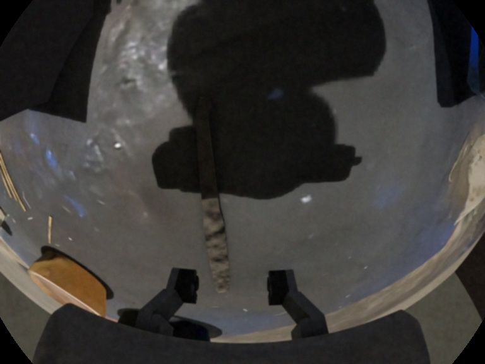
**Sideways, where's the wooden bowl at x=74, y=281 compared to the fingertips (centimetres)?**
34.2 cm to the left

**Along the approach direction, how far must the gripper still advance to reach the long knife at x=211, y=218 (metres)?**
0.099 m

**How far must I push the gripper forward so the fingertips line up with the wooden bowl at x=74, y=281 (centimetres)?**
4.6 cm

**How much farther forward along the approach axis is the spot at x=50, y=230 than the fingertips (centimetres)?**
8.4 cm

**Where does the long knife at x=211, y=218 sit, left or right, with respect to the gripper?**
left

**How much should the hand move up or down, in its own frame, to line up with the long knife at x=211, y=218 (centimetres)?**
3.8 cm down

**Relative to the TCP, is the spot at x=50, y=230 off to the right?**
no

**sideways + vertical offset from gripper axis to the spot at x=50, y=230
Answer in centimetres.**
36.5 cm to the left; 9.1 cm down

